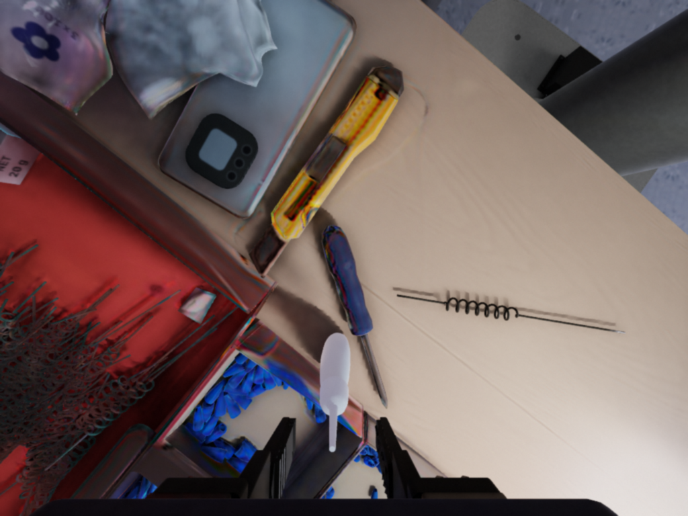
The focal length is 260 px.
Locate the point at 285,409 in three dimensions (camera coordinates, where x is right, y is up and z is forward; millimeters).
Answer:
(-50, -128, 221)

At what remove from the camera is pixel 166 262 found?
20.8cm

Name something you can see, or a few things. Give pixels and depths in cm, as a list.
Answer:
- white glue bottle (339, 360): 17.8 cm
- black spring wire (476, 309): 21.3 cm
- blue-handled screwdriver (355, 304): 19.5 cm
- coiled metal wire (94, 424): 19.5 cm
- yellow utility knife (302, 208): 19.6 cm

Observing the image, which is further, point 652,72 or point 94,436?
point 652,72

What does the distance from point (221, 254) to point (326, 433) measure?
0.172 metres

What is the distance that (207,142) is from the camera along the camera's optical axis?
191 millimetres

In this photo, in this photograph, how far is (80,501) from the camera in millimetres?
65

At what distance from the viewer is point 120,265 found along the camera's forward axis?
209mm

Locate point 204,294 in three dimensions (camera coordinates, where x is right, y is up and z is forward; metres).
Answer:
(-0.108, -0.028, 0.203)

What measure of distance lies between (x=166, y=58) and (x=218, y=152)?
0.069 m

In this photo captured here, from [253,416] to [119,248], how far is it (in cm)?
17.5

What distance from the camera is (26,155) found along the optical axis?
19.3cm

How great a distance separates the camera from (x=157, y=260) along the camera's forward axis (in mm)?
208

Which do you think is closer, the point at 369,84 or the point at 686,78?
the point at 369,84

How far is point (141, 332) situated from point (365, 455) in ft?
0.702

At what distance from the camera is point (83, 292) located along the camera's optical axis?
8.29 inches

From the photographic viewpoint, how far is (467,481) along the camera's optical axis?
0.258 feet

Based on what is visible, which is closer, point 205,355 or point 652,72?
point 205,355
